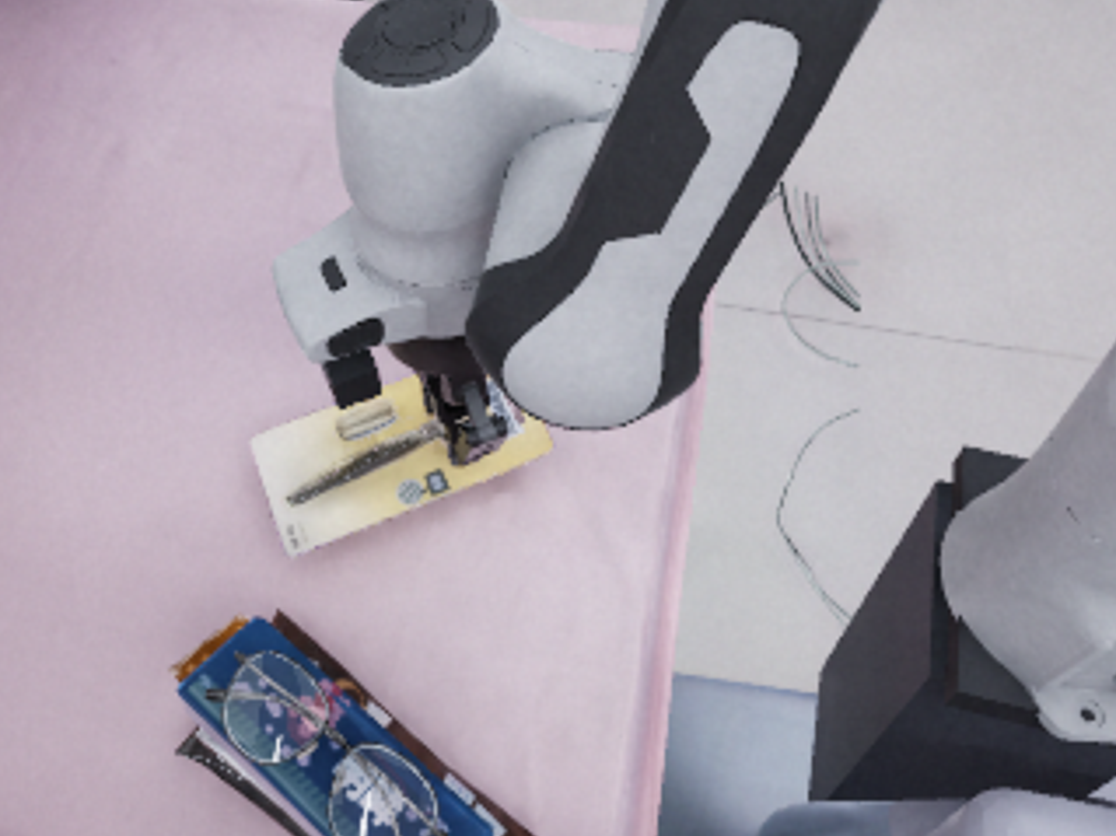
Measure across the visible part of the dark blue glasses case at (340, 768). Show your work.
True span ≈ 5.8 cm
Edge pixels: (292, 818), (380, 727)
Span in the image = √((380 - 292)² + (818 - 727)²) = 127 px
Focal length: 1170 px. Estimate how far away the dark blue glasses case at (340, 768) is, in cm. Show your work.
Distance from the camera = focal length · true span / span in the image = 1170 · 5.8 / 127 = 53.4 cm
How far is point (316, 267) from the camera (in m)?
0.61
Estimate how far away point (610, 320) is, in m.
0.45
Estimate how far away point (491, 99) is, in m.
0.50
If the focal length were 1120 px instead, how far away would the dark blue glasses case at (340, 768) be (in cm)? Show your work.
Distance from the camera = focal length · true span / span in the image = 1120 · 5.8 / 127 = 51.1 cm
